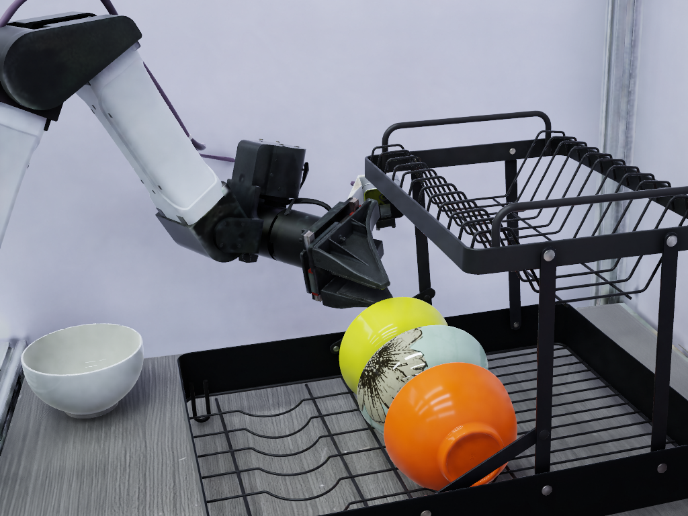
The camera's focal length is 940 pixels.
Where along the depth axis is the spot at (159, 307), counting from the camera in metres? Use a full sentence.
The range from the camera to the spot at (159, 307) is 1.136 meters.

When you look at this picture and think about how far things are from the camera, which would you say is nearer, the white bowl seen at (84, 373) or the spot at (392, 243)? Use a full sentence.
Looking at the white bowl seen at (84, 373) and the spot at (392, 243), what sits nearer the lens is the white bowl seen at (84, 373).

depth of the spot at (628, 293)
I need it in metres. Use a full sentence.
The distance from the camera to the spot at (628, 293) is 0.673 meters.

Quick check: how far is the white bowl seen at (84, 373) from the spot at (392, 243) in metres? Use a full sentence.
Taking depth into account, the white bowl seen at (84, 373) and the spot at (392, 243) are 0.432 meters apart.

